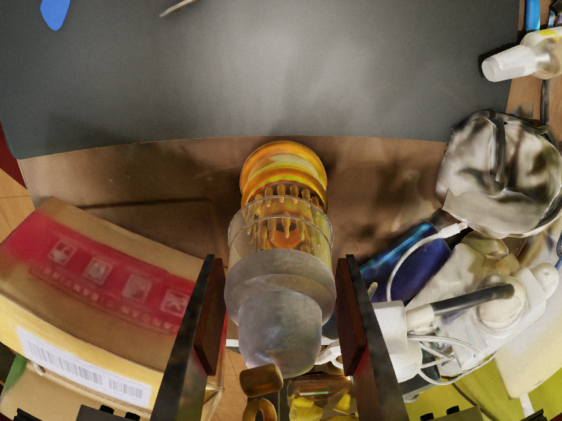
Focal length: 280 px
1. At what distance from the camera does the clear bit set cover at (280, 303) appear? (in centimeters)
Roughly 8.9 centimeters
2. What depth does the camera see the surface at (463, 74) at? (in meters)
Roughly 0.145 meters
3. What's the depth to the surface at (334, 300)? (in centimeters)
Roughly 10.1 centimeters
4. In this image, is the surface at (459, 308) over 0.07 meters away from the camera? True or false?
True
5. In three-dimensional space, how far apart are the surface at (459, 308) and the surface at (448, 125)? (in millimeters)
Roughly 120 millimeters
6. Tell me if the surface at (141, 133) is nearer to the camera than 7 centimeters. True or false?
False
